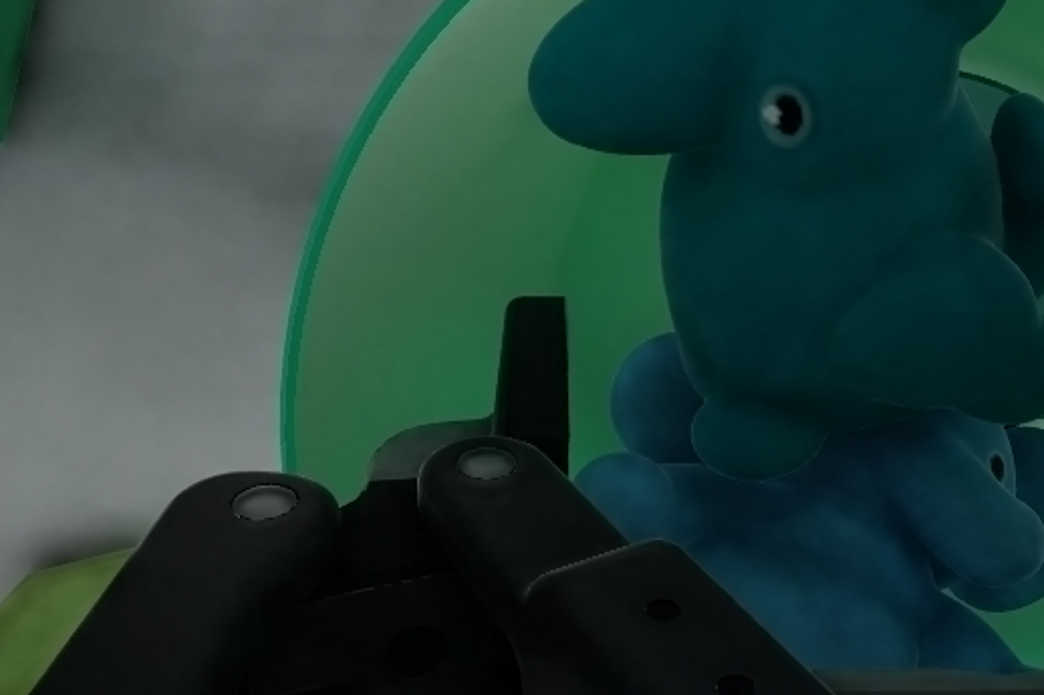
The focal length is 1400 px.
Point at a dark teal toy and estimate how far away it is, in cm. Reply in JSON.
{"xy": [768, 119], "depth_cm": 15.5}
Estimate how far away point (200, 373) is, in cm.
24.9
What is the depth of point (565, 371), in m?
0.142
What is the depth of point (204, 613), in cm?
10.1
